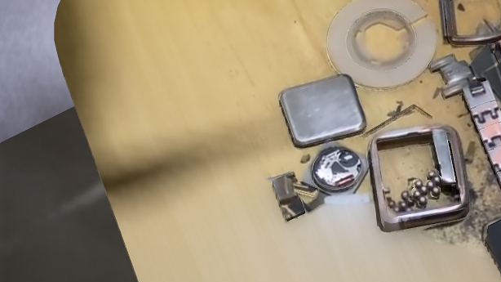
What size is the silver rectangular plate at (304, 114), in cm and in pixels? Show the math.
Physical size ≈ 3.4 cm
Edge pixels: (288, 122), (359, 101)
Apparent size = √((359 - 288)² + (122 - 101)²) = 74 px
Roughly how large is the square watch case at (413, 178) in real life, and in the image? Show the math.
Physical size ≈ 3.9 cm
Edge pixels: (375, 185), (464, 170)
Apparent size = √((464 - 375)² + (185 - 170)²) = 90 px
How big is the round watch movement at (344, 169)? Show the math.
Physical size ≈ 2.2 cm
Edge pixels: (313, 169), (362, 169)
Apparent size = 362 - 313 = 49 px
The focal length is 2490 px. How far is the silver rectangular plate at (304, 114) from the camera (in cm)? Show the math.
Depth = focal length × physical size / apparent size = 2490 × 3.4 / 74 = 114.4 cm
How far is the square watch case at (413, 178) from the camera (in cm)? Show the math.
Depth = focal length × physical size / apparent size = 2490 × 3.9 / 90 = 107.9 cm
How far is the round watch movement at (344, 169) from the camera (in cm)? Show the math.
Depth = focal length × physical size / apparent size = 2490 × 2.2 / 49 = 111.8 cm
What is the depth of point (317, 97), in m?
1.12
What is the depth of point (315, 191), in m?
1.10
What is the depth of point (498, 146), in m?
1.10
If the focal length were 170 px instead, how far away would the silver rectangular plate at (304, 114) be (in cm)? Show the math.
Depth = focal length × physical size / apparent size = 170 × 3.4 / 74 = 7.8 cm
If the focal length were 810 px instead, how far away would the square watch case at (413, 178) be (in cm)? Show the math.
Depth = focal length × physical size / apparent size = 810 × 3.9 / 90 = 35.1 cm
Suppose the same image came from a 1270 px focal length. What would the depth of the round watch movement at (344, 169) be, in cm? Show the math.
Depth = focal length × physical size / apparent size = 1270 × 2.2 / 49 = 57.0 cm
